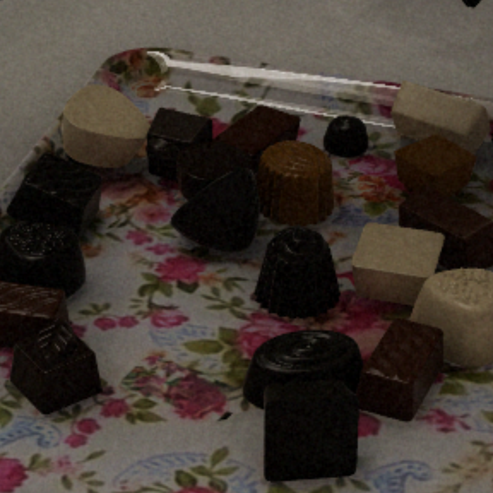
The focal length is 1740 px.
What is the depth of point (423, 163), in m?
0.63
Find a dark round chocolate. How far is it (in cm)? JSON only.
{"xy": [293, 262], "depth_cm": 56.8}
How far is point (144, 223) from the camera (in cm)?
62.4
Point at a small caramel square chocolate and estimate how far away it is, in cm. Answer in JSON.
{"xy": [418, 168], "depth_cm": 62.5}
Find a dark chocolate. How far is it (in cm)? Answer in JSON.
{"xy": [319, 440], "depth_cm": 50.5}
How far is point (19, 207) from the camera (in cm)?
60.9
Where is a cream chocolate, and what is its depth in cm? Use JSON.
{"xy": [440, 303], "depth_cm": 55.2}
